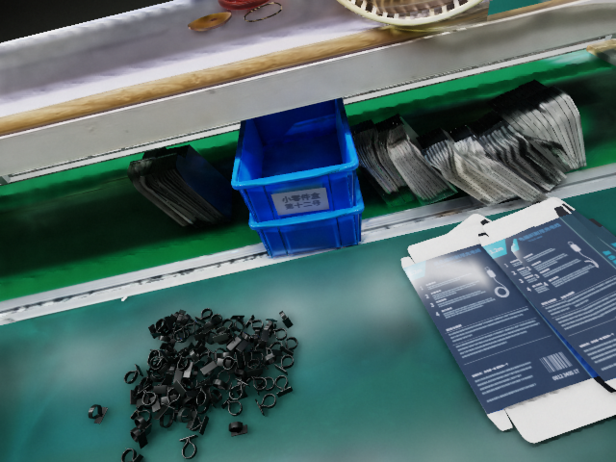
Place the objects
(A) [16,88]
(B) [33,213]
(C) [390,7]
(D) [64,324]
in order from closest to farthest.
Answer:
(C) [390,7] → (A) [16,88] → (D) [64,324] → (B) [33,213]

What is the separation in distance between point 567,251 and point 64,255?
0.652m

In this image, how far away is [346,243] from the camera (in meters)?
0.462

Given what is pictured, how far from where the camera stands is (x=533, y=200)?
0.452m

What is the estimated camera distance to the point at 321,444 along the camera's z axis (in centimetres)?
31.7

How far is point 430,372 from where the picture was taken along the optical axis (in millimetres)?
343

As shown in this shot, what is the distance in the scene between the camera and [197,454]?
1.078 ft

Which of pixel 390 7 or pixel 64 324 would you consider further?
pixel 64 324

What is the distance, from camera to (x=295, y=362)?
37.1 centimetres

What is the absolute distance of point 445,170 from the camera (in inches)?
16.47

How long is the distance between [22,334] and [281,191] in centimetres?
36.5

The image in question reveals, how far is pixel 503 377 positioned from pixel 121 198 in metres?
0.597

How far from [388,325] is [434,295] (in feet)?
0.193

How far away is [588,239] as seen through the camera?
15.70 inches

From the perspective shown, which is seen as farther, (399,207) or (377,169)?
(399,207)

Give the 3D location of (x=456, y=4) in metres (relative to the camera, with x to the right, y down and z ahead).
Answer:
(0.130, -0.198, 0.327)

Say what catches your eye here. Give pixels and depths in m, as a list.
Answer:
- black flat cartons (177, 173): 0.470 m
- dark blue flat carton (586, 325): 0.338 m

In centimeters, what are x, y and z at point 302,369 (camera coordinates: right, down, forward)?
(-0.5, 13.5, 36.6)
